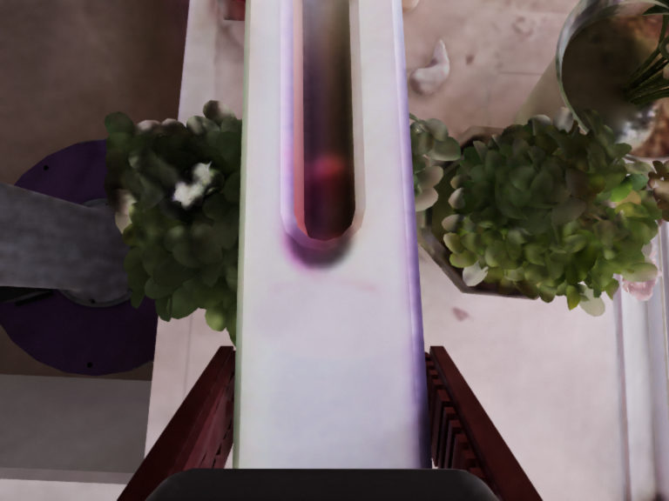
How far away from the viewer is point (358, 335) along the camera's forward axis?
0.089 metres

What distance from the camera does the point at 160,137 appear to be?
28.2 centimetres

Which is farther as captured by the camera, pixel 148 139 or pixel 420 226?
pixel 420 226

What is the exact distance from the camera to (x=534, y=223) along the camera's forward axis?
0.319 metres

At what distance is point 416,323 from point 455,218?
0.911 feet

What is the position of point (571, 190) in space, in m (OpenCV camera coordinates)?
(0.211, -0.054, 0.315)

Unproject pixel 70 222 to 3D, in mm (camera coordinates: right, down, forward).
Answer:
(-457, -49, 616)

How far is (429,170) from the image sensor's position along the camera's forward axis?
29.2 cm

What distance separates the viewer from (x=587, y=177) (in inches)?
12.46

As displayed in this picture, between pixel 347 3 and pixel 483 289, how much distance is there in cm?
36.9

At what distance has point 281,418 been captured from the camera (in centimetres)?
8.8

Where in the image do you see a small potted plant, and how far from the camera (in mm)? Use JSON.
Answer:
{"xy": [538, 221], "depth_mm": 318}

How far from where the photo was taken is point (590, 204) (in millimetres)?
321

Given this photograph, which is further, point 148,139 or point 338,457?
point 148,139

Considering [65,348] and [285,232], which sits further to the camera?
[65,348]

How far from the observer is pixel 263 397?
0.090 m

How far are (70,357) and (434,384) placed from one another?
966mm

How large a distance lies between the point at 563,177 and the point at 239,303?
1.089 feet
